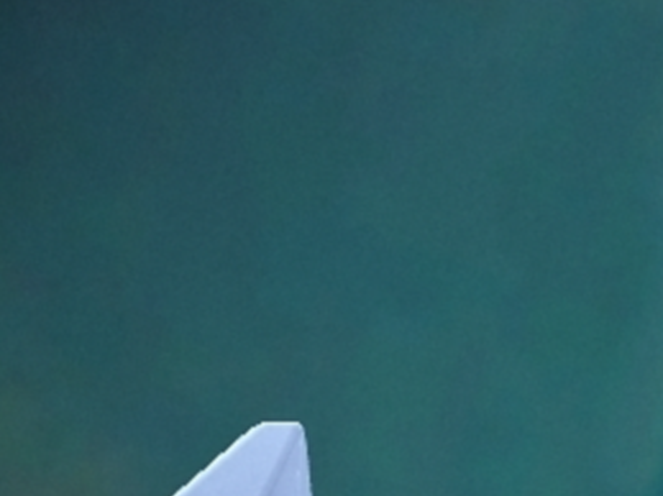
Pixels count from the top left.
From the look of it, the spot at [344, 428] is 7 in from the camera.
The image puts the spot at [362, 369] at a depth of 7 in.
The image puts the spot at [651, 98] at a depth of 7 in.
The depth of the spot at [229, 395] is 7 in.
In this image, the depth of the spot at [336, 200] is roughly 7 in.
